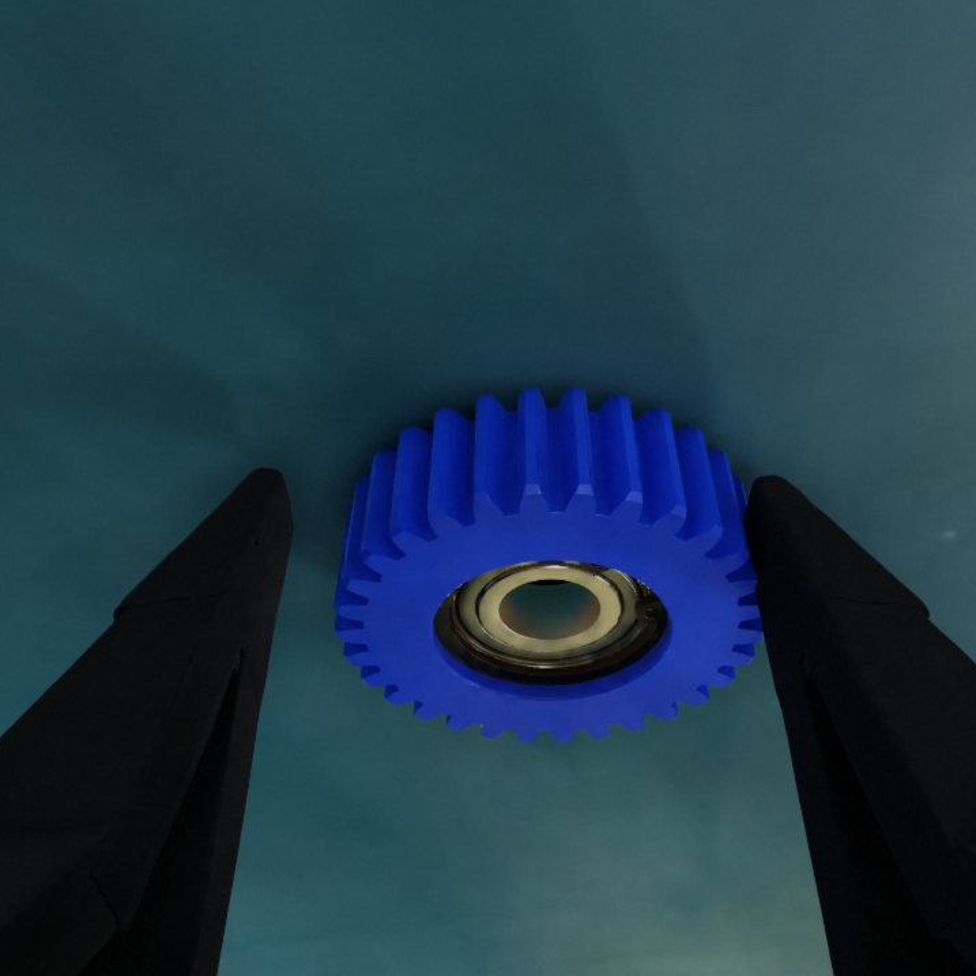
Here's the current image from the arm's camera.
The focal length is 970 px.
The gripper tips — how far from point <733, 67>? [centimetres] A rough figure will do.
about 6 cm

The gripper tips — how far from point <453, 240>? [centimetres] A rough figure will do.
about 4 cm

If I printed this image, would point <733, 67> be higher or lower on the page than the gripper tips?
higher

